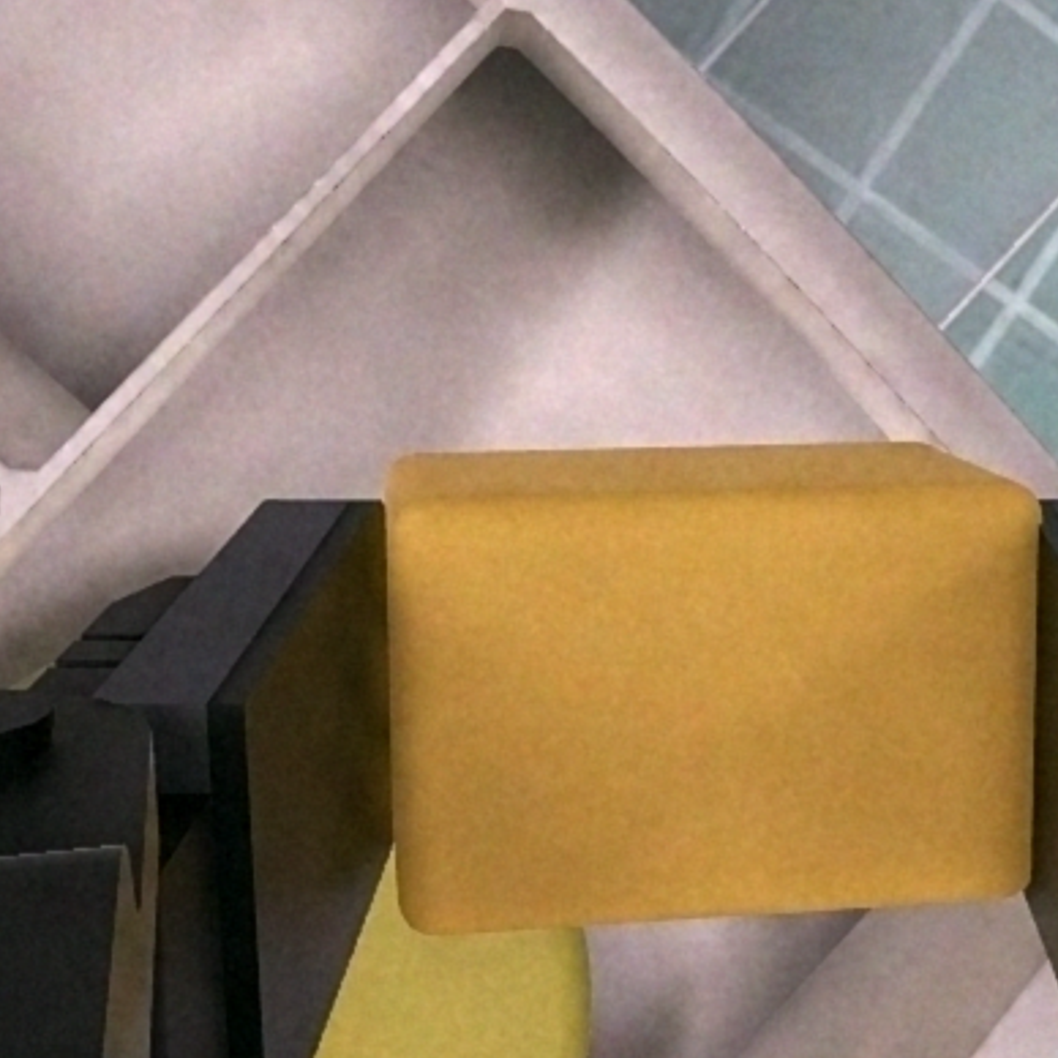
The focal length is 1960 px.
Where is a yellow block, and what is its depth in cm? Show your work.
Location: (666, 590)
Opposite edges: (390, 694), (1035, 679)
Size in pixels = √((1035 − 390)² + (694 − 679)²) = 645 px
Physical size ≈ 3.5 cm
Depth = focal length × physical size ÷ size in pixels = 1960 × 3.5 ÷ 645 = 10.6 cm
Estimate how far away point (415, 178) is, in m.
0.18
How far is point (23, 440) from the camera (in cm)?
14.9
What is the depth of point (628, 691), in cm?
10.5
